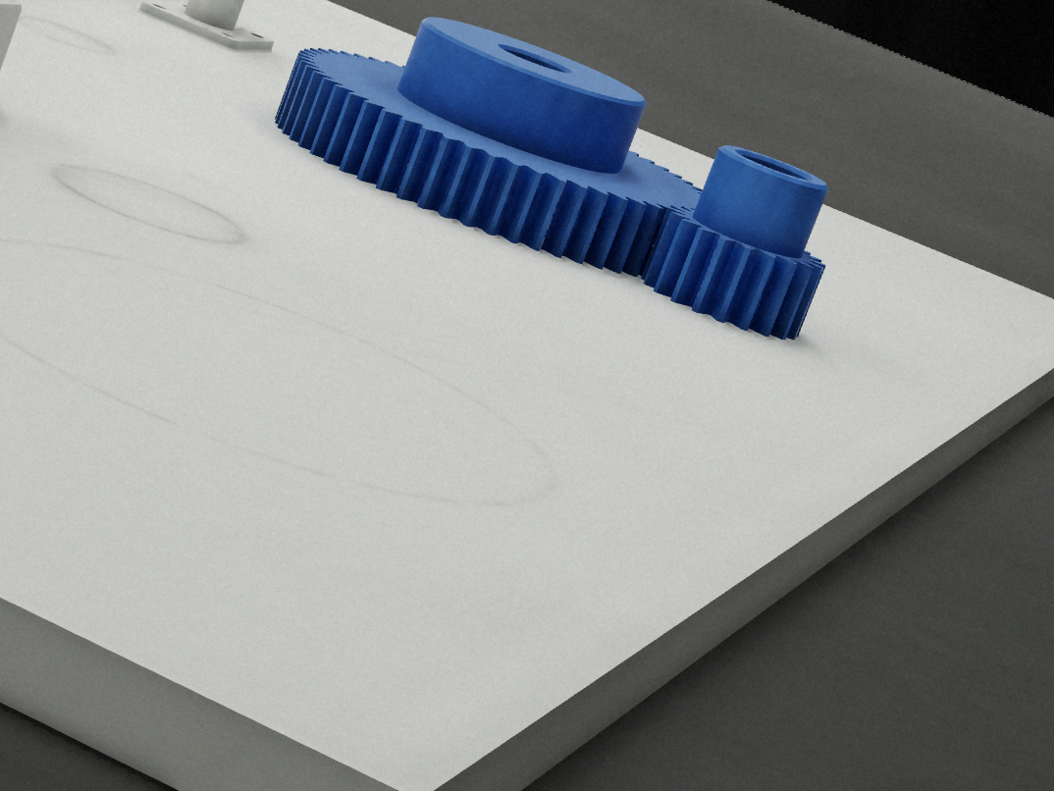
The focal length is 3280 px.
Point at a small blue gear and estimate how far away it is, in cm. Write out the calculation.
Location: (752, 267)
Edge pixels: (667, 208), (824, 270)
Span in pixels = sqrt((824 - 667)**2 + (270 - 208)**2) = 169 px
Real span ~ 2.2 cm
Depth = focal length * real span / span in pixels = 3280 * 2.2 / 169 = 42.7 cm
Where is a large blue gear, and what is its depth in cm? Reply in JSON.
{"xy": [556, 150], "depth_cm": 44.3}
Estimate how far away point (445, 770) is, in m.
0.217
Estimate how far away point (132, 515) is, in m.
0.248
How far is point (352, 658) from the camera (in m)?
0.234
